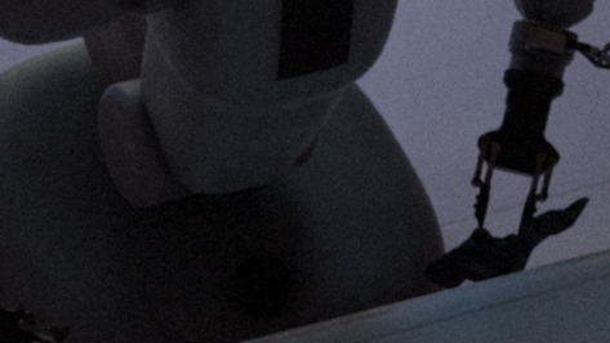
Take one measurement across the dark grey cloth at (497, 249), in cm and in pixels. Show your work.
True size ≈ 16.6 cm
Opposite edges: (424, 271), (564, 230)
Apparent size = √((564 - 424)² + (271 - 230)²) = 146 px
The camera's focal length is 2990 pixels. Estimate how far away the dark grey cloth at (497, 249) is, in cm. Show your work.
Depth = focal length × true size / apparent size = 2990 × 16.6 / 146 = 340.0 cm
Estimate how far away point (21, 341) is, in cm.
307.0
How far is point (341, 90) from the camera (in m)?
3.089
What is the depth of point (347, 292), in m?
3.323
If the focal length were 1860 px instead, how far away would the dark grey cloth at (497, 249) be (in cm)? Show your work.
Depth = focal length × true size / apparent size = 1860 × 16.6 / 146 = 211.5 cm
